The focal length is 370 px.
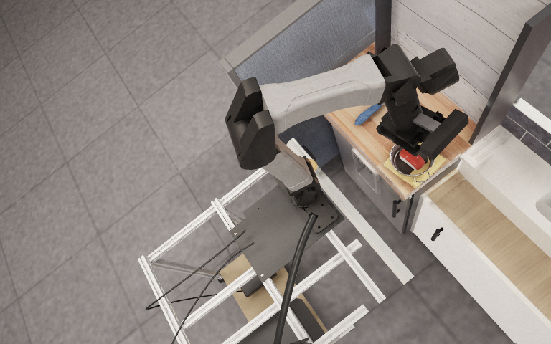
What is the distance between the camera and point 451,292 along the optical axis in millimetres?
1323

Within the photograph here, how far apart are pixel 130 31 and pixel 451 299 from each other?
2176 mm

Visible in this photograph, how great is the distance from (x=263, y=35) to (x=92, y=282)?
1.45m

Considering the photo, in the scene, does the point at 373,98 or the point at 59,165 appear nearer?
the point at 373,98

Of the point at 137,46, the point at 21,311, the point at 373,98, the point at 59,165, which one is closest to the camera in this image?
the point at 373,98

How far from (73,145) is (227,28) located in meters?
1.06

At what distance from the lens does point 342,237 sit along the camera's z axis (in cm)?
149.1

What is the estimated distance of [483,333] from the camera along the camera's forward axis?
1.26 meters

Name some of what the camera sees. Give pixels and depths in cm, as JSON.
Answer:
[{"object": "spoon", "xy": [366, 116], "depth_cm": 96.7}, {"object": "silver metal pot", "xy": [399, 163], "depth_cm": 91.0}, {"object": "white cabinet door", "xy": [505, 309], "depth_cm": 102.8}]

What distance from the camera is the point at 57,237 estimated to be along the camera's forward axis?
187.4 centimetres

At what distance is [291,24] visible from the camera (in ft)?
2.84

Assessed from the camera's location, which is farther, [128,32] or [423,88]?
[128,32]

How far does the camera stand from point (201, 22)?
210.4 cm

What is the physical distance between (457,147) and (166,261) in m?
0.87

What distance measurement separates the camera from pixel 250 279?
0.96 m

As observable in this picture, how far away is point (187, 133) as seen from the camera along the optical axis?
187.1cm

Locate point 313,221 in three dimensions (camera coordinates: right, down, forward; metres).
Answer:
(0.056, 0.073, 0.553)

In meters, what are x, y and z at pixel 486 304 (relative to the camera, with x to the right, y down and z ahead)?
(0.665, 0.419, 1.175)
